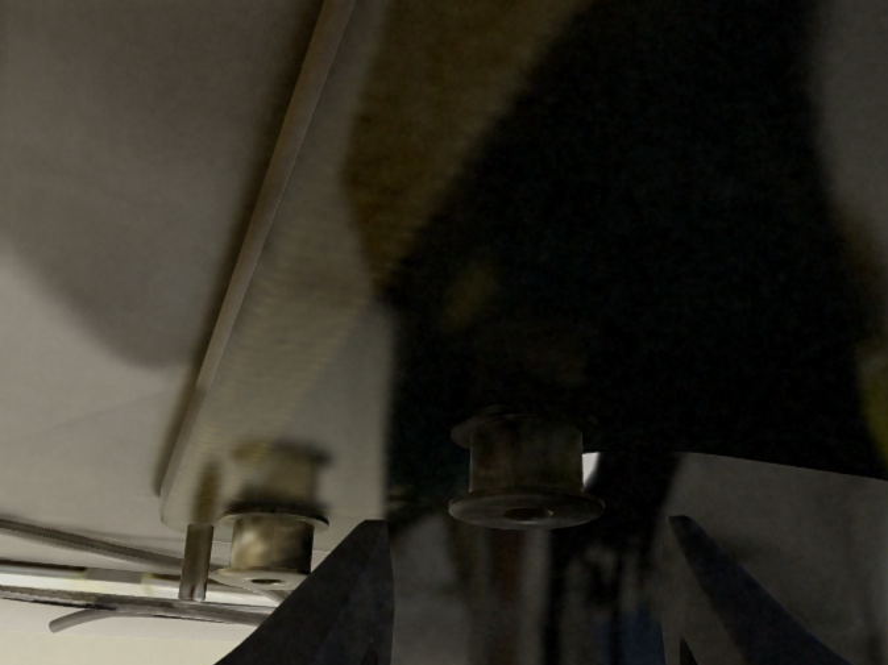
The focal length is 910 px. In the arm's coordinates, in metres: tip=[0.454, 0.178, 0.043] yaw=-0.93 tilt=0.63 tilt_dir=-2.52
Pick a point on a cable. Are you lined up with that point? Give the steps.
Cable: at (111, 551)
Going straight down, the gripper lands at: (525, 420)
Error right in the picture ≈ -0.105 m
Error up in the picture ≈ -0.110 m
Picture right, in the arm's axes = (cos(yaw), sin(yaw)) = (cos(-0.93), sin(-0.93)) = (0.598, -0.802)
Picture up, in the arm's axes = (-sin(yaw), cos(yaw)) = (0.802, 0.598)
Move = error right * picture right + error up * picture up = -0.105 * (0.598, -0.802) + (-0.110) * (0.802, 0.598) = (-0.151, 0.018) m
New position = tip + move = (0.454, 0.178) + (-0.151, 0.018) = (0.303, 0.196) m
Distance to move = sqrt((-0.151)^2 + 0.018^2) = 0.152 m
Lined up (within 0.02 m)? 0.152 >= 0.02, so no
